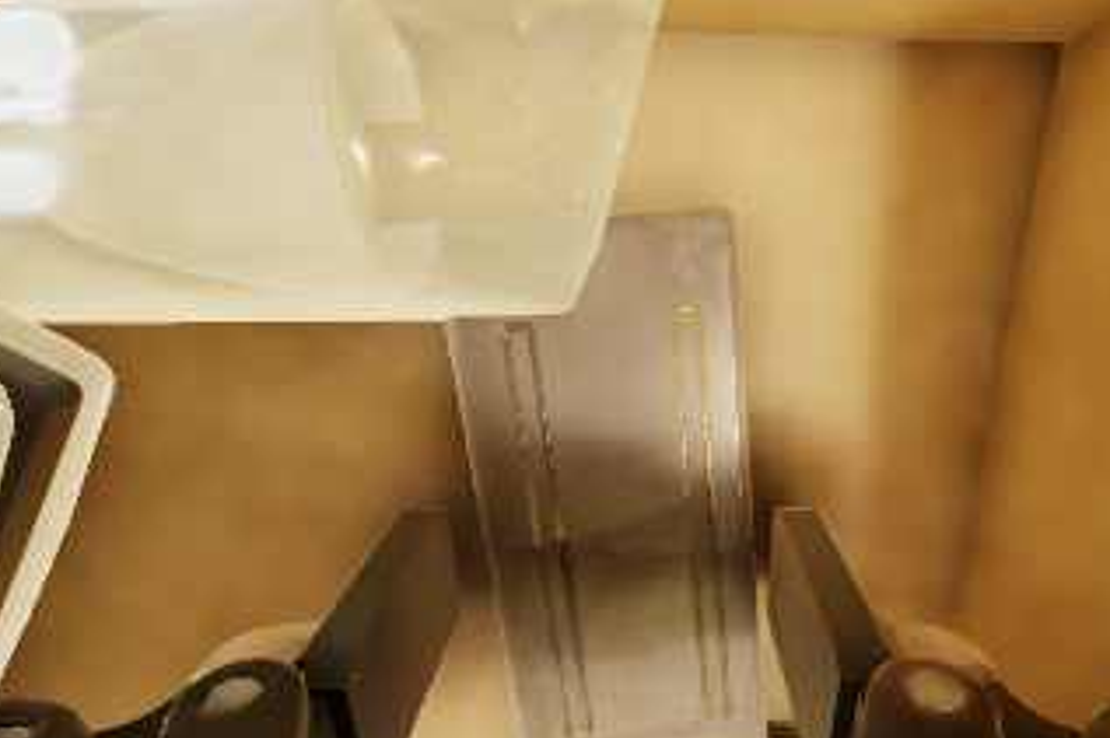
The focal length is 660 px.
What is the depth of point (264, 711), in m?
0.061
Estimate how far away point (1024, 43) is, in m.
0.103
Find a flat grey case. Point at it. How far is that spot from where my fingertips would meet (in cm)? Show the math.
Where the fingertips would meet: pixel (609, 551), depth ≈ 11.3 cm
Flat grey case: pixel (590, 610), depth ≈ 10.7 cm
Ahead = object depth − fingertip depth = 10.7 − 11.3 = -0.6 cm
Right of the fingertips ≈ -0.3 cm
Down from the fingertips ≈ 0.9 cm
Total distance = √(ahead² + right² + down²) = √((-0.6)² + (-0.3)² + 0.9²) = 1.1 cm
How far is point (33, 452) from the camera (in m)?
0.080
